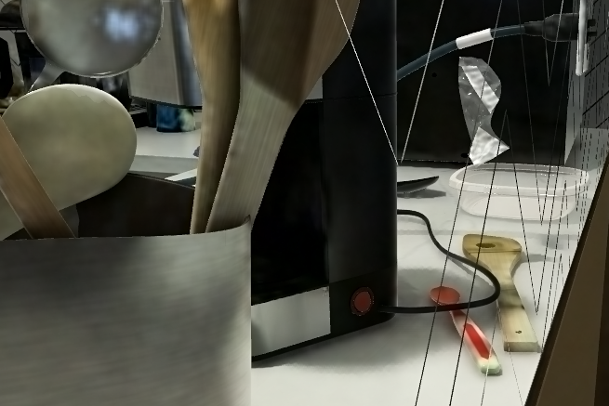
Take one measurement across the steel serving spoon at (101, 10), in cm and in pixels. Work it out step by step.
Actual span ≈ 6.7 cm
Endpoints: (21, 18), (162, 5)
Span in pixels = √((162 − 21)² + (18 − 5)²) = 142 px
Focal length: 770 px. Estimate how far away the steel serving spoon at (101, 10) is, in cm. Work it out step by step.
Depth = focal length × actual span / span in pixels = 770 × 6.7 / 142 = 36.3 cm
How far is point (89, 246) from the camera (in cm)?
28.4
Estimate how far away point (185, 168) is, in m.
1.363
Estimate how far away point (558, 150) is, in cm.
120.0
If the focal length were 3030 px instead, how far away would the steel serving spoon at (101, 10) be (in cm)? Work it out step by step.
Depth = focal length × actual span / span in pixels = 3030 × 6.7 / 142 = 143.0 cm
